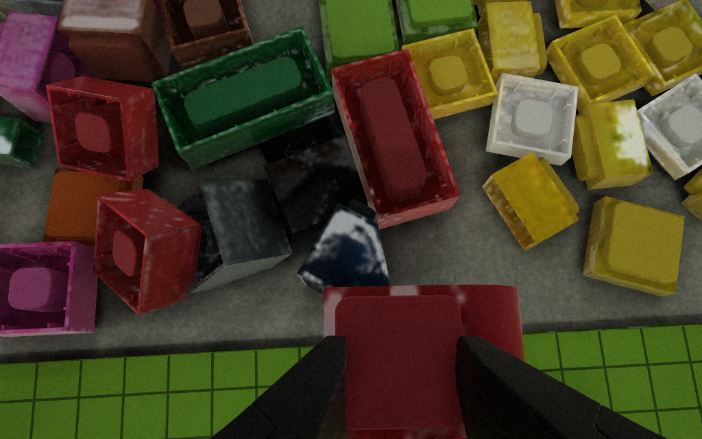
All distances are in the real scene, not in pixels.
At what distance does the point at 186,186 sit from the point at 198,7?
0.241 feet

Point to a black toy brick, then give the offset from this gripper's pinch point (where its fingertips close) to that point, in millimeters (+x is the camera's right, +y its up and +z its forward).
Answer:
[320, 158], offset (-20, 51, 84)

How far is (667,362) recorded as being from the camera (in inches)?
7.54

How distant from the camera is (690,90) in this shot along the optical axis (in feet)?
0.721

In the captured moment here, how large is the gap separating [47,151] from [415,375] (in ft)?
0.632

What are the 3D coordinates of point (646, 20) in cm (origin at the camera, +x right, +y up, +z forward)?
(12.9, 8.6, 22.5)

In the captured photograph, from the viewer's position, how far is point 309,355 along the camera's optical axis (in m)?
0.091

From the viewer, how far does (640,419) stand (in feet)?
0.613

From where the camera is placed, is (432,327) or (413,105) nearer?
(432,327)

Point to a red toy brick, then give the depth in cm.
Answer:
(129, 243), 17.7 cm

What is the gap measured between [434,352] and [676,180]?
0.170 metres

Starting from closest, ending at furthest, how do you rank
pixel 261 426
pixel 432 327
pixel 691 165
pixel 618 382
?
1. pixel 261 426
2. pixel 432 327
3. pixel 618 382
4. pixel 691 165

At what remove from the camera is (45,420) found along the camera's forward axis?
18.6cm

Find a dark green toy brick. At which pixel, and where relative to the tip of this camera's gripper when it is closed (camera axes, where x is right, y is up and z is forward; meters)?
(209, 113), offset (-0.063, 0.070, 0.094)

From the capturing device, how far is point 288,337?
0.662 feet

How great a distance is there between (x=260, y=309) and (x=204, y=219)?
0.044 metres

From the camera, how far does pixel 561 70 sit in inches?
8.66

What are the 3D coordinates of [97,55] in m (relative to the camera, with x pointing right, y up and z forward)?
(-0.102, 0.065, 0.206)

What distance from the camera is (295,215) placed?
0.196 metres

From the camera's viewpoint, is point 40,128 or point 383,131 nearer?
point 383,131

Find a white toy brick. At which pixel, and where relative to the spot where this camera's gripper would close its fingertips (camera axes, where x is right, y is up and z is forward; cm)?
(527,113), offset (6.4, 7.3, 10.5)
